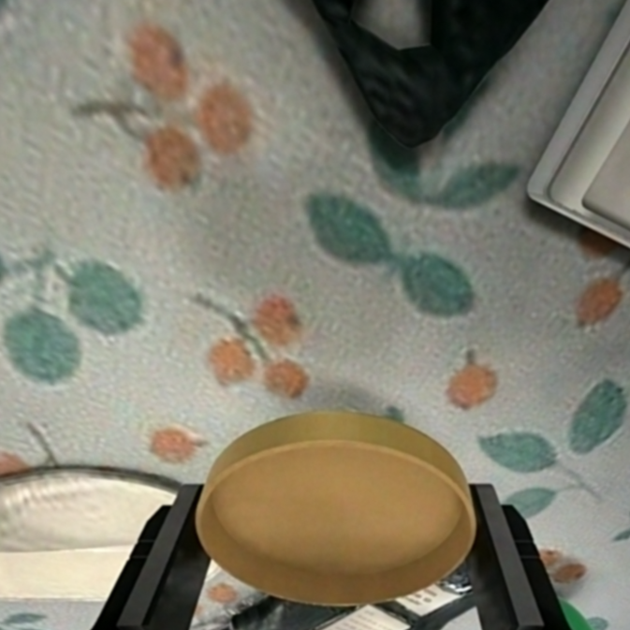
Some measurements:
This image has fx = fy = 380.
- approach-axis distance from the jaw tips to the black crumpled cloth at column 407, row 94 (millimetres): 58
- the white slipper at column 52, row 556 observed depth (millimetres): 221
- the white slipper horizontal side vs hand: left
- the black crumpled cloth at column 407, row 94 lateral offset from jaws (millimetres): 20 to the right
